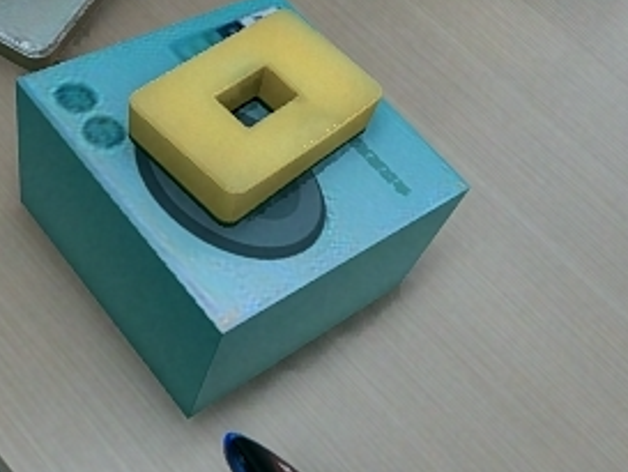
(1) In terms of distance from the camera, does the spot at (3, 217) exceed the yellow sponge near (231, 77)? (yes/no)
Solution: Yes.
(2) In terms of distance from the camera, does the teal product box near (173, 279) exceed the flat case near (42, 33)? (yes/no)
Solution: No.
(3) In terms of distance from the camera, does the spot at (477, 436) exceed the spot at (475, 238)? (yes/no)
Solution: No.
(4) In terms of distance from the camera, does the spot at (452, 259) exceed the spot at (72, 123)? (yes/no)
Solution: Yes.
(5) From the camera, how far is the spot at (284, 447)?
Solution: 39.2 centimetres.
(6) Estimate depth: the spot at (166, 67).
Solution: 38.5 centimetres.
